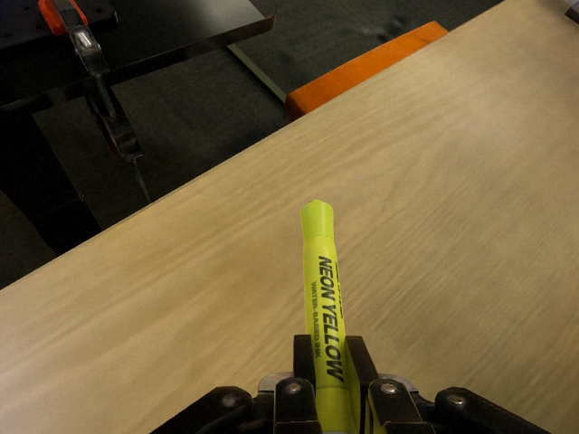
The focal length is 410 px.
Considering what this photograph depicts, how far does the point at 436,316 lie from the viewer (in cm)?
28.9

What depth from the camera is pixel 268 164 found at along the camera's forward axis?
1.079 feet

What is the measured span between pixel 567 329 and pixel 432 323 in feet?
0.35

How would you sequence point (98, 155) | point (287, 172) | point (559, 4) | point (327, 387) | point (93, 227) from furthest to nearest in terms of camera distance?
1. point (98, 155)
2. point (93, 227)
3. point (559, 4)
4. point (287, 172)
5. point (327, 387)

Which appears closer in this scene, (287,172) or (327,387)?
(327,387)

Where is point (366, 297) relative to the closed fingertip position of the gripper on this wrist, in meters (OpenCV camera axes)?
(0.039, -0.001, 0.119)

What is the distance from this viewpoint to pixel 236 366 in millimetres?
253

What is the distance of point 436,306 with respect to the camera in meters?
0.29

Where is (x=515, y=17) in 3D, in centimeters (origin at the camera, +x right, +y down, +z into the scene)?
(26.8, -23.7, 48.3)

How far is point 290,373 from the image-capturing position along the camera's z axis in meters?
0.14

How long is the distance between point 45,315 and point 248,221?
0.467 feet

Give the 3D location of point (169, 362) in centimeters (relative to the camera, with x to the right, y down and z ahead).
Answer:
(-7.3, 8.9, 24.9)

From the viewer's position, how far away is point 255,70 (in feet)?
4.54

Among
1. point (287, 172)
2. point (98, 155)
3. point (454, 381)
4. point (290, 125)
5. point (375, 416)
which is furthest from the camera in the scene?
point (98, 155)

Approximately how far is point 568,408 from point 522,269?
0.10 m

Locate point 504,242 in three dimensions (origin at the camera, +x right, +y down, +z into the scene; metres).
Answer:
(0.173, 0.021, 0.328)

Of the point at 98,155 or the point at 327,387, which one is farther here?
the point at 98,155

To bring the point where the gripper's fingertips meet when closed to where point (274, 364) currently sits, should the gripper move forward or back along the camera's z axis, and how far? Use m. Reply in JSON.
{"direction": "forward", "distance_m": 0.088}

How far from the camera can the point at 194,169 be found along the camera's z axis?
3.905 feet

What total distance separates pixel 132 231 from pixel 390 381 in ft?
0.71

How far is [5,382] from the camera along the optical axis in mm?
231

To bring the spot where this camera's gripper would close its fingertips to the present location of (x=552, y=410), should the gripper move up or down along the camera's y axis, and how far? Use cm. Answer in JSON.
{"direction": "down", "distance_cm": 7.1}

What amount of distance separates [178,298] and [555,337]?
0.27 m

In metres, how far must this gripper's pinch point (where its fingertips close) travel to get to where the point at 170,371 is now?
0.12

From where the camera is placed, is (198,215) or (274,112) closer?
(198,215)

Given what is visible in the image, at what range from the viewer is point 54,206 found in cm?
54.1

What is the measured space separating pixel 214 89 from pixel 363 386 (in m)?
1.33
